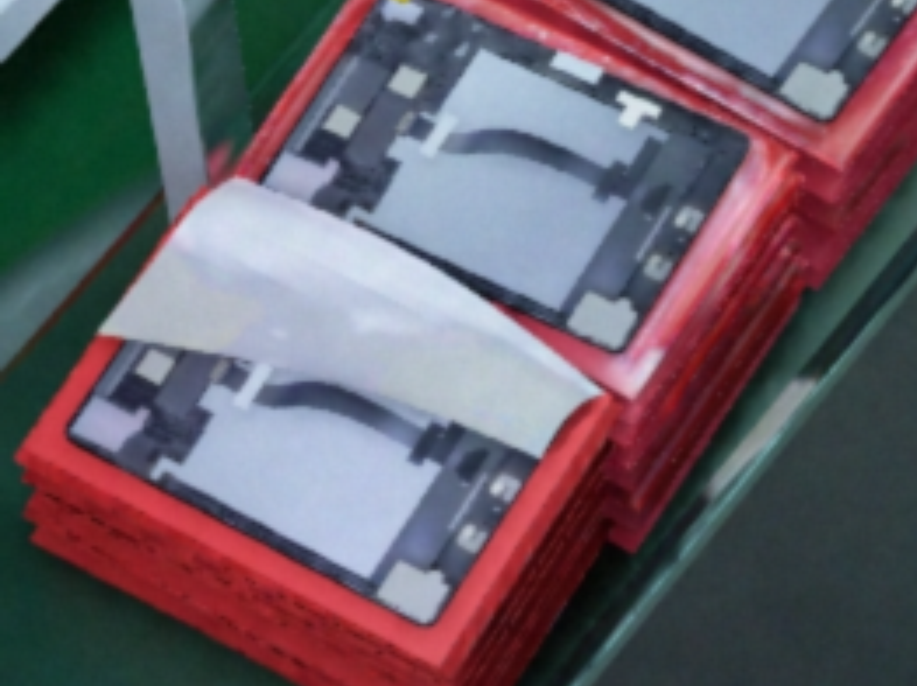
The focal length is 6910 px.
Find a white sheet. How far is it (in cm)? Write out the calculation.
Pixel: (449, 341)
Endpoints: (158, 252), (580, 371)
Size in pixels = √((580 - 158)² + (371 - 252)²) = 438 px
True size ≈ 25.8 cm
Distance from the camera = focal length × true size / size in pixels = 6910 × 25.8 / 438 = 407.0 cm
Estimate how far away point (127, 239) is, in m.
4.25
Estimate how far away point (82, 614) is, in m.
4.13
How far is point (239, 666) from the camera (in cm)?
412.2
